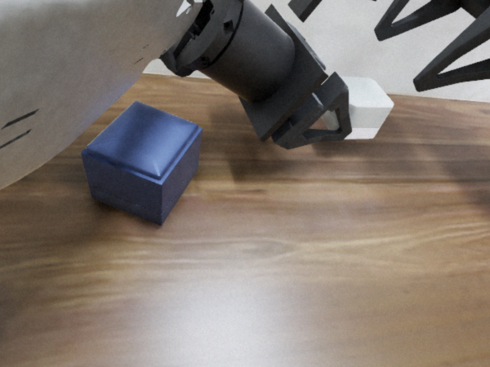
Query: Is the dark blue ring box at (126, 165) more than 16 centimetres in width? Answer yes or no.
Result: no
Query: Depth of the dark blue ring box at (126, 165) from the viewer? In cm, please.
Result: about 21.3 centimetres
